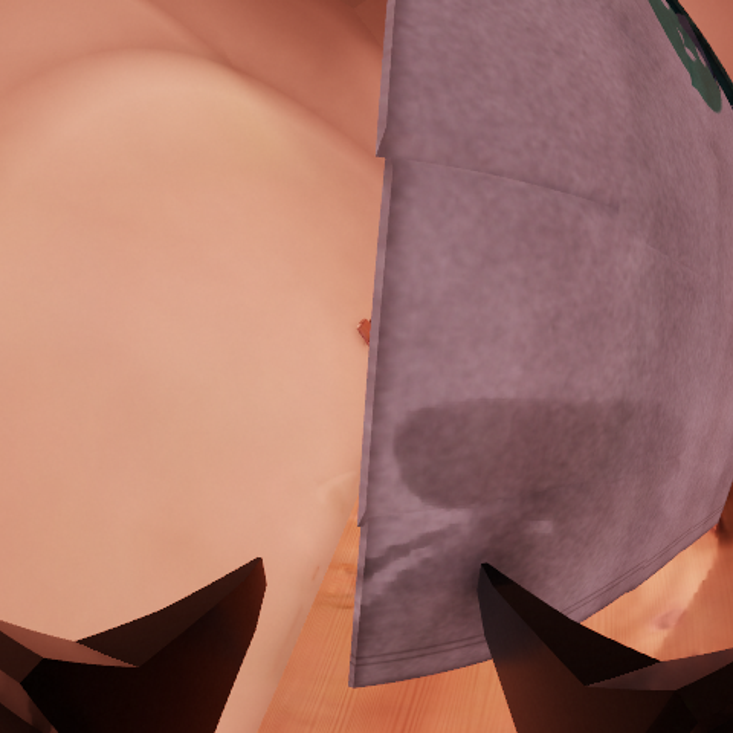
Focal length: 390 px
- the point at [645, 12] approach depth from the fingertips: 12 millimeters
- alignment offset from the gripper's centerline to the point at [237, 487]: left 196 millimeters; down 140 millimeters
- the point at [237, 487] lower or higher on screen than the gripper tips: higher
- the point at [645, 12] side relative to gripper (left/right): right
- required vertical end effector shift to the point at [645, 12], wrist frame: up 207 millimeters
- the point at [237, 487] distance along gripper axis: 357 millimeters
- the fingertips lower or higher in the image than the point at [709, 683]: higher
